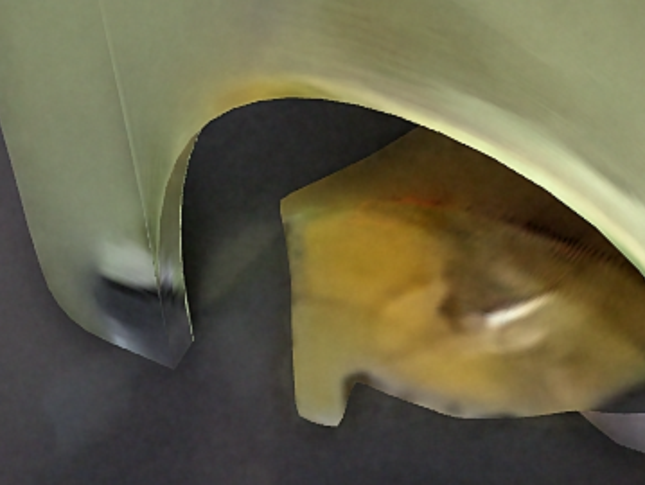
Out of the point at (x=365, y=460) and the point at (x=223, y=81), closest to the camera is the point at (x=223, y=81).
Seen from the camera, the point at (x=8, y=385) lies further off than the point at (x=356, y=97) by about 12.2 cm.
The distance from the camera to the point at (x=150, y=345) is 40.5 cm.
